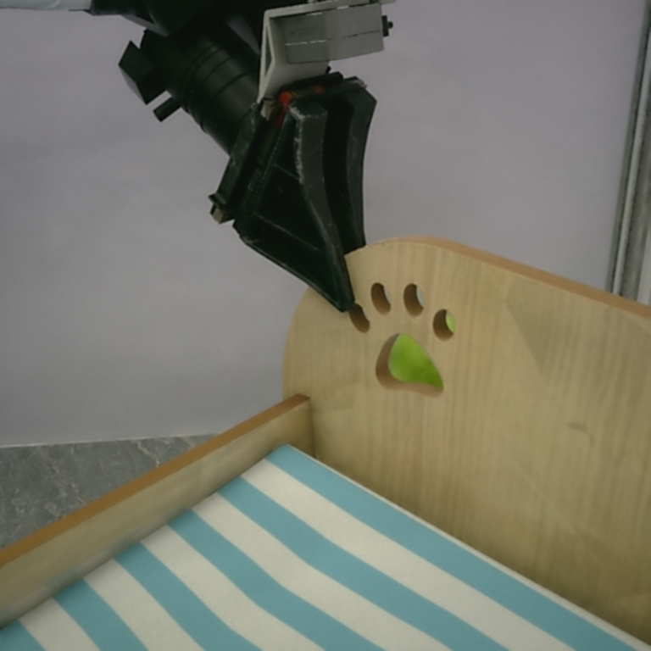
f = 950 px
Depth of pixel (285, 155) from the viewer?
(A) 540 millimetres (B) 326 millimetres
A

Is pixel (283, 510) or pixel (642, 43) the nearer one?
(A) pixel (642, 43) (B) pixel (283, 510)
B

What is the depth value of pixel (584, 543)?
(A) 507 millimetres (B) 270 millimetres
A

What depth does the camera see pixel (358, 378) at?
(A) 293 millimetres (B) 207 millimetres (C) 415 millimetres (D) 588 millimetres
D

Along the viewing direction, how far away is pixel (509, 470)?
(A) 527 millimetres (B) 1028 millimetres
A

